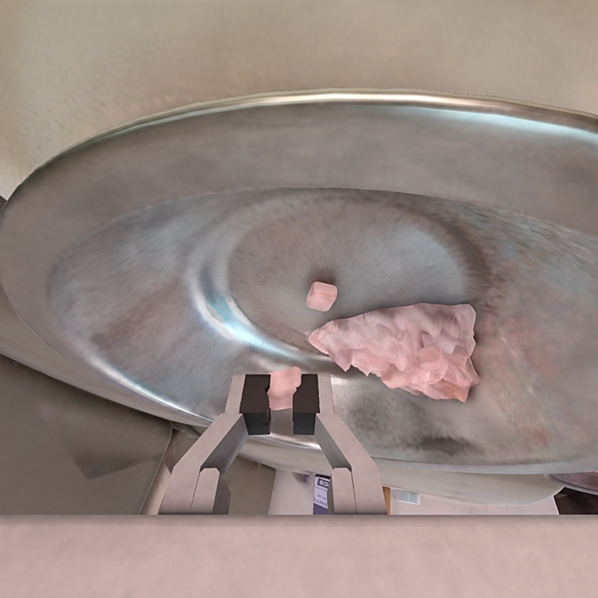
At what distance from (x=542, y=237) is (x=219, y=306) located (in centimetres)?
19.1

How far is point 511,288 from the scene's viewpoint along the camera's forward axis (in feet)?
0.453

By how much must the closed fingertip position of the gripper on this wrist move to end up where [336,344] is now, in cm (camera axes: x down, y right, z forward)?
(0.2, 3.6, 9.7)

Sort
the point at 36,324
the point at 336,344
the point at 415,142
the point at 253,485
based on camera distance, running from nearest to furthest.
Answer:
the point at 415,142
the point at 36,324
the point at 336,344
the point at 253,485

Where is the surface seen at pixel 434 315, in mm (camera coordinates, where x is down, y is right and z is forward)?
(11, 86, 171)

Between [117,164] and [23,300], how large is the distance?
0.088m

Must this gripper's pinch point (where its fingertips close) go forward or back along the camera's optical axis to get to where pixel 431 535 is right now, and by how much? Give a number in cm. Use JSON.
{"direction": "back", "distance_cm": 5.1}

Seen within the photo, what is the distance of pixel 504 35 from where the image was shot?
78 millimetres

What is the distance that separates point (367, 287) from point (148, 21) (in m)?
0.151

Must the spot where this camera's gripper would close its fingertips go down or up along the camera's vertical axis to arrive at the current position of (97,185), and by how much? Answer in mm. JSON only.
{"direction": "up", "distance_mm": 55}

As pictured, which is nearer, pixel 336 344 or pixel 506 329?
pixel 506 329

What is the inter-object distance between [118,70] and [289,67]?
67 millimetres

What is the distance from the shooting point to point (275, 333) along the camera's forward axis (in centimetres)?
24.1

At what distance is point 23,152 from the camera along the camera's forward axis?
13.9cm

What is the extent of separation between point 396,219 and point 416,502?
5.892 feet

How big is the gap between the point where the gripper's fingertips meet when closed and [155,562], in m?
0.064

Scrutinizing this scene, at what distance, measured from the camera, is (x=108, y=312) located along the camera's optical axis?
137 mm

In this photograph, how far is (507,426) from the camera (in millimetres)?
173

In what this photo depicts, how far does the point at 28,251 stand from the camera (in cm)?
7.2

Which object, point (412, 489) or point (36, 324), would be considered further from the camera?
point (412, 489)

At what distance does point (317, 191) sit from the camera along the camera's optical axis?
0.121 metres

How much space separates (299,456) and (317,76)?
4.021 feet

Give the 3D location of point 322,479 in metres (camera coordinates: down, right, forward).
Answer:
(1.026, 0.131, 1.525)

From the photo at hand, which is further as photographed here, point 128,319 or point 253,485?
point 253,485

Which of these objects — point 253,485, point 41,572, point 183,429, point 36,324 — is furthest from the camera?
point 253,485

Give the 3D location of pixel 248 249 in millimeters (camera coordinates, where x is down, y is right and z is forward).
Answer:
(-30, -31, 163)

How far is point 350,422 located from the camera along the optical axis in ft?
0.828
